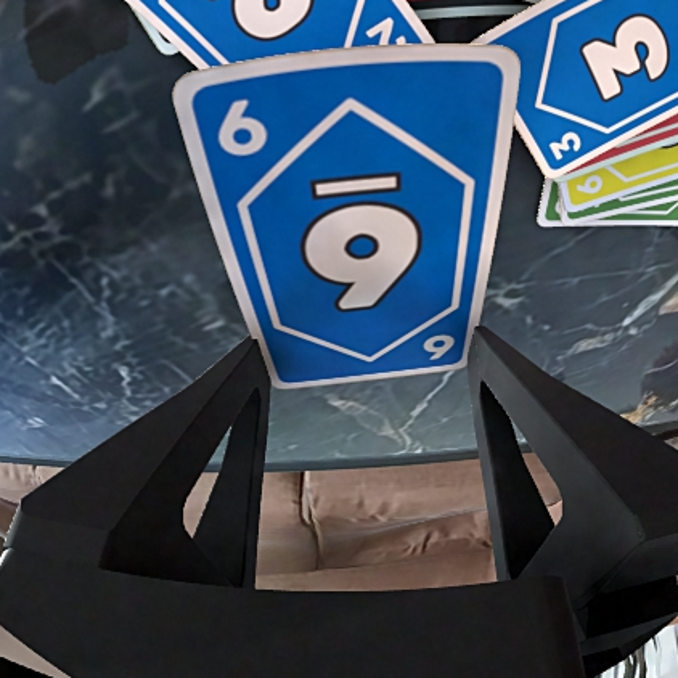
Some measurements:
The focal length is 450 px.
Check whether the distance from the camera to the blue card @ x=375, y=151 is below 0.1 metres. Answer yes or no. Yes.
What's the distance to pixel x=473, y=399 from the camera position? ~0.112 metres.
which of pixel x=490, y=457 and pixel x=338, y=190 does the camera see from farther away Pixel x=490, y=457.
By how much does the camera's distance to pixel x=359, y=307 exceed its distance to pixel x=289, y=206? ~0.022 metres.
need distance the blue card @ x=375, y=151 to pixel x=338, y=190 ~0.010 metres.
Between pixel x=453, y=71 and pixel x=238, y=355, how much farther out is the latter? ~0.037 metres.
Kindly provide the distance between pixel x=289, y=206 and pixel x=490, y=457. ~0.071 metres.
